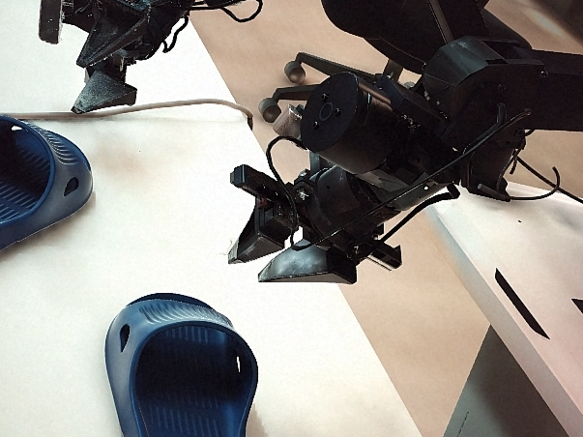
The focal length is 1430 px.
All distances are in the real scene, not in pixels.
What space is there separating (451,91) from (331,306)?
463 millimetres

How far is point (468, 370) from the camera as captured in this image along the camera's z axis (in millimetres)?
3077

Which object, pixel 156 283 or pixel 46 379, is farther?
pixel 156 283

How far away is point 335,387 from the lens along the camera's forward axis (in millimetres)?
1286

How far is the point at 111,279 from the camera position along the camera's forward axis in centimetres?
130.8

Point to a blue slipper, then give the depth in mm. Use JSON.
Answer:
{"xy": [164, 409], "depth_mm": 1118}

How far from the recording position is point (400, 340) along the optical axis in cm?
308.4

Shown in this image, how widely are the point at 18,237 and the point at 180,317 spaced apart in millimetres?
220

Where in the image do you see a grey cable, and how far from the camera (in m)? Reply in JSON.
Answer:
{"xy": [245, 110], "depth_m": 1.775}

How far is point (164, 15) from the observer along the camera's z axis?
1515mm

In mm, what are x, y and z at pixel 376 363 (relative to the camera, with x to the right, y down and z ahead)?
(81, 137, 1354)

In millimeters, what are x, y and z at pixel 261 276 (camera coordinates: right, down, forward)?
(-24, 48, 1158)

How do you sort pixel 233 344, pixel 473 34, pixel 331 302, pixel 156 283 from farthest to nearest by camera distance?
pixel 473 34
pixel 331 302
pixel 156 283
pixel 233 344

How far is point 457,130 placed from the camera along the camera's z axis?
1.004m

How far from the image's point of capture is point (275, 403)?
48.20 inches

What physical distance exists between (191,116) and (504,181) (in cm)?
43.0

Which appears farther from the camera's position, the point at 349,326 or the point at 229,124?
the point at 229,124

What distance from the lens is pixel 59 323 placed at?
1210mm

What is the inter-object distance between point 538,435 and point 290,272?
2.235 feet
